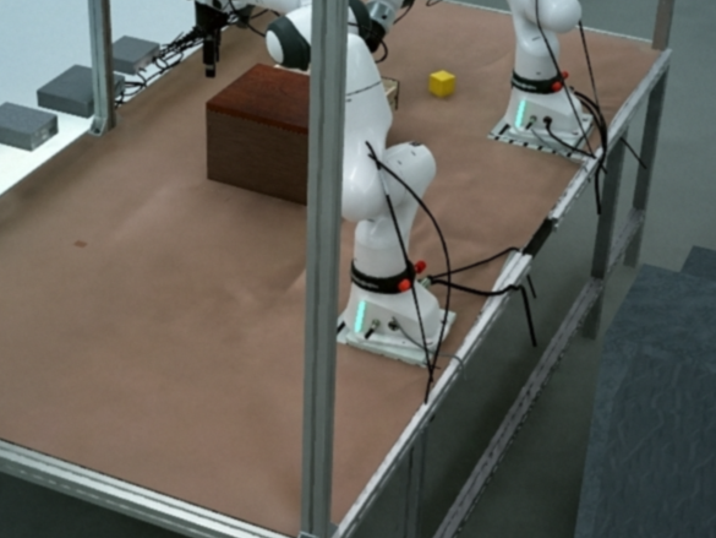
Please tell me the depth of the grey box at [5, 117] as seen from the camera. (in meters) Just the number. 3.90
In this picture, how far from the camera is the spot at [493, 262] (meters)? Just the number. 3.47
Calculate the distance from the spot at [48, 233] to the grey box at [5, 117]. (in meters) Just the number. 0.53
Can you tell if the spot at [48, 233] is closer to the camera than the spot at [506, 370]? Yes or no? yes
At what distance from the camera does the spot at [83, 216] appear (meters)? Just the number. 3.58
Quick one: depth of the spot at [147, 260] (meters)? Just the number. 3.43
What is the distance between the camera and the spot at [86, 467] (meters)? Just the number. 2.81
